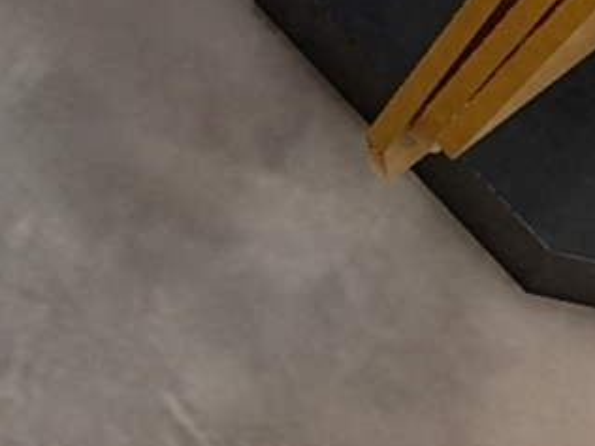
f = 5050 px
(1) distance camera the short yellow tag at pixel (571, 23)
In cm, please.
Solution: Around 70.1 centimetres.
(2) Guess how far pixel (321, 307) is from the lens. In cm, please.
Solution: Around 78.5 centimetres.
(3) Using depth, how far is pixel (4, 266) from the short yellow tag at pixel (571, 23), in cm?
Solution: Around 11.4 centimetres.
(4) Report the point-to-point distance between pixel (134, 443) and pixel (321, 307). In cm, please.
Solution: Around 4.3 centimetres.
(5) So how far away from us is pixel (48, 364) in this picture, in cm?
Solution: Around 76.3 centimetres.
